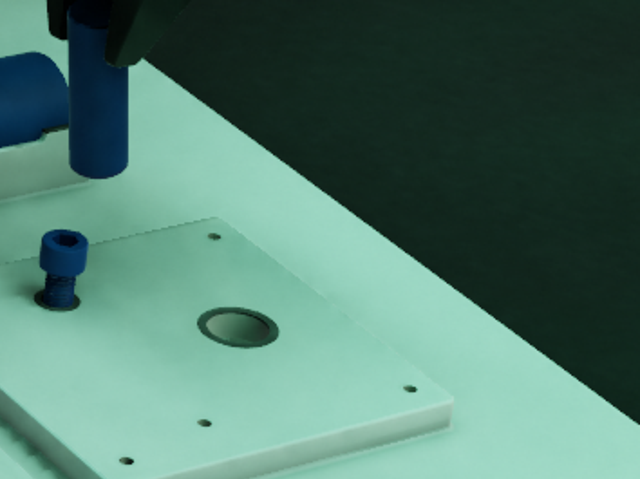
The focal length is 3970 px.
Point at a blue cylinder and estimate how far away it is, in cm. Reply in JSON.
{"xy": [96, 114], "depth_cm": 105.9}
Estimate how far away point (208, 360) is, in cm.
105.1
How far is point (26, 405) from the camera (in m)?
1.02
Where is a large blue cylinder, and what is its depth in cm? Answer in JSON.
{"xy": [31, 80], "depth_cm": 113.4}
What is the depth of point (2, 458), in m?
1.00
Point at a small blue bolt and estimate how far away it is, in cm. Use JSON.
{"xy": [60, 273], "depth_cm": 106.0}
